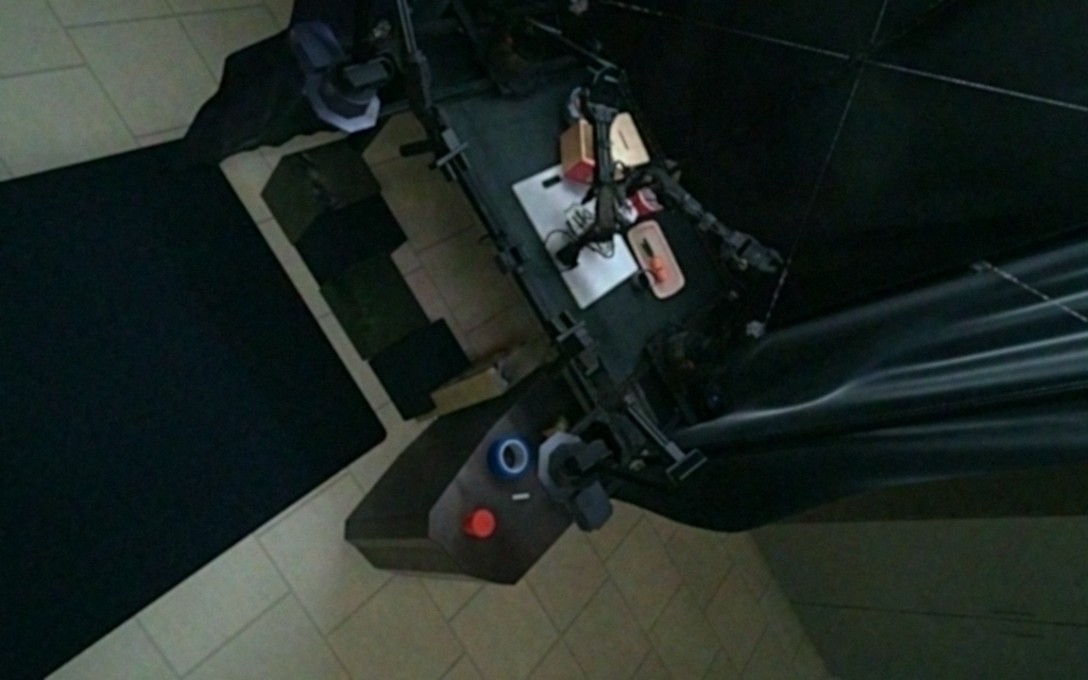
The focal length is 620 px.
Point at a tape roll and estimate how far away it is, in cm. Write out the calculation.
Position in the image: (521, 448)
Edges: (487, 462), (528, 452)
Apparent size = sqrt((528 - 487)^2 + (462 - 452)^2) = 42 px
Physical size ≈ 10.9 cm
Depth = focal length * physical size / apparent size = 620 * 10.9 / 42 = 160.9 cm
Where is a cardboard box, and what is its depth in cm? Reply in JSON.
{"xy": [475, 377], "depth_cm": 173.1}
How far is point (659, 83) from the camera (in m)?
1.894
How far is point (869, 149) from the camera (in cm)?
161.2
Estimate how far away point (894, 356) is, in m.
1.391
